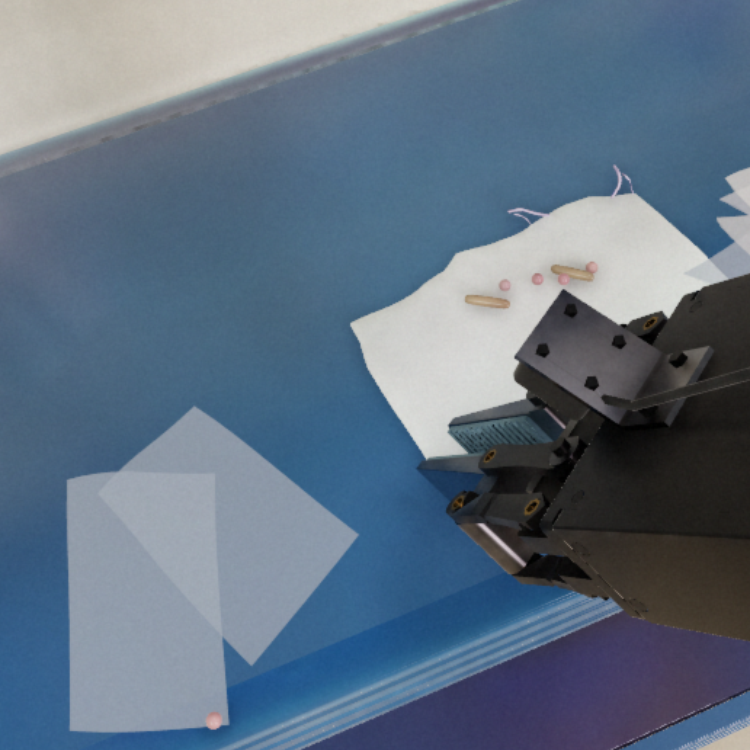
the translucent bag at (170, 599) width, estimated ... 6.7 centimeters
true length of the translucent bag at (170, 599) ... 10.8 centimeters
